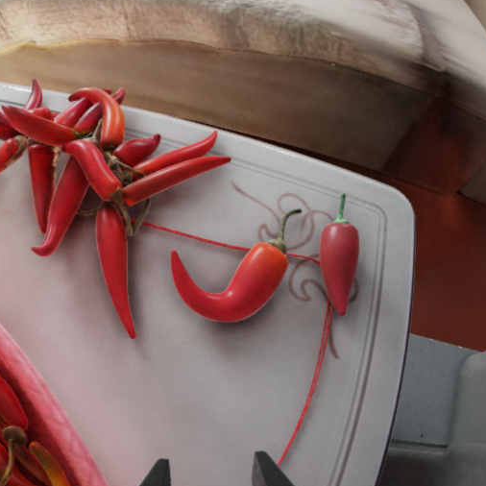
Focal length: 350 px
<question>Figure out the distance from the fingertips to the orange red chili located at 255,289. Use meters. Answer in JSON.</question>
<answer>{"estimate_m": 0.099}</answer>
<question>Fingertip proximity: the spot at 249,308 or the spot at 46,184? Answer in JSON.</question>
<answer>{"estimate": "spot at 249,308"}</answer>
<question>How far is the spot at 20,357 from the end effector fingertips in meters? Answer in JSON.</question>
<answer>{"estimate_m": 0.090}</answer>
